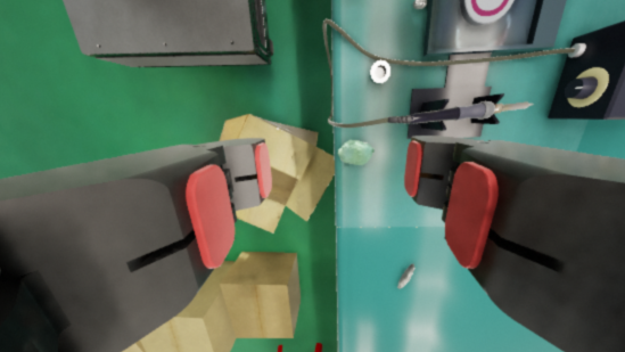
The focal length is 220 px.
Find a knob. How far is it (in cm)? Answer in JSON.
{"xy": [588, 84], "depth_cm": 28.1}
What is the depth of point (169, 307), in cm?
6.1
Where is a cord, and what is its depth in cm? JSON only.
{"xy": [361, 49], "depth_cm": 32.1}
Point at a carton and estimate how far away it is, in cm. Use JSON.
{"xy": [269, 307], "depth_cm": 115.1}
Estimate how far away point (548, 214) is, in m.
0.049
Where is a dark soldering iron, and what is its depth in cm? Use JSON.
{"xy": [487, 108], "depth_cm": 28.2}
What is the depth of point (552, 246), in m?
0.050
